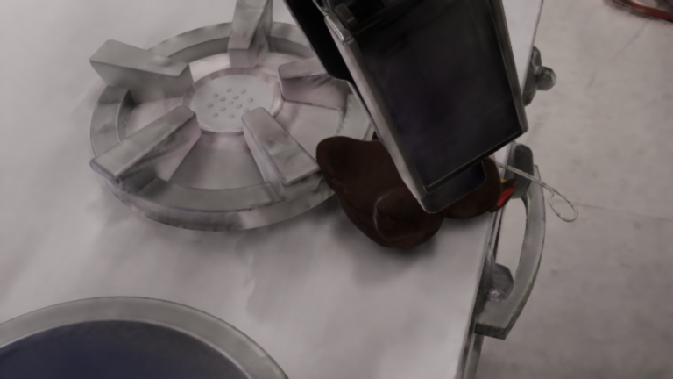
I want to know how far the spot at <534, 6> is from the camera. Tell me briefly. 41.4 cm, roughly.
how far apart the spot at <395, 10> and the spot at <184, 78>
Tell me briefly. That's roughly 22.7 cm.
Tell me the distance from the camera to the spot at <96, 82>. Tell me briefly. The camera is 39.3 cm from the spot at <96, 82>.
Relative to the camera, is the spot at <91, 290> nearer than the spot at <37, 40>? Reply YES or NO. YES.
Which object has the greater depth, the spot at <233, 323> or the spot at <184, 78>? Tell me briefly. The spot at <184, 78> is deeper.
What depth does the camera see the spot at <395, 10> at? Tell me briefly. I'd estimate 14.6 cm.
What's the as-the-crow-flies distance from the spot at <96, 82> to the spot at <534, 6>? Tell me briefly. Best guess: 23.0 cm.
